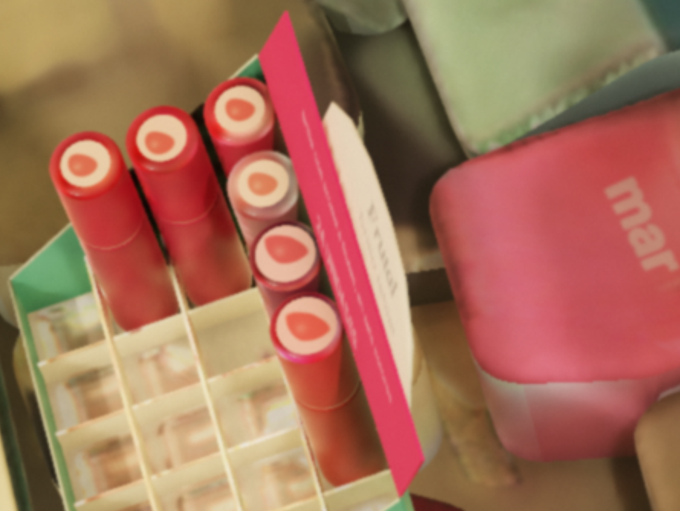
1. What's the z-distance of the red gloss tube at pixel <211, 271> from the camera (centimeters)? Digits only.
120.0
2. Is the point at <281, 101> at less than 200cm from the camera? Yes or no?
yes
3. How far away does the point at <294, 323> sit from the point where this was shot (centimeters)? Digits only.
112.6
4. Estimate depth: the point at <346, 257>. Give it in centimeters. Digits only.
111.1
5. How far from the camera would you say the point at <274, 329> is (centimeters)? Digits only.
112.7
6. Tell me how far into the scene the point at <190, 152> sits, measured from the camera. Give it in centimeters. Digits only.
114.6
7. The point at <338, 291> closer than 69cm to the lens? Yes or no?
no
